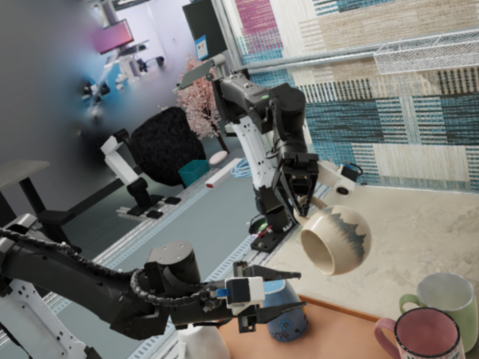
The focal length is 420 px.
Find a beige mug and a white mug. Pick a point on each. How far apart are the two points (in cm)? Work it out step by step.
Beige mug: pixel (334, 234), depth ≈ 62.2 cm
White mug: pixel (208, 355), depth ≈ 75.8 cm
Offset in the image plane ≈ 32.1 cm
Depth offset = 75.8 - 62.2 = 13.6 cm
Straight-line distance = sqrt(offset in the image plane^2 + depth offset^2) = sqrt(32.1^2 + 13.6^2) = 34.9 cm
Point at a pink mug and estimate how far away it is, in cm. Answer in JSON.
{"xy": [423, 348], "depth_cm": 65.5}
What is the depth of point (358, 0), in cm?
107.7
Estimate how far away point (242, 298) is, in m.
0.55
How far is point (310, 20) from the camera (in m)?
1.19
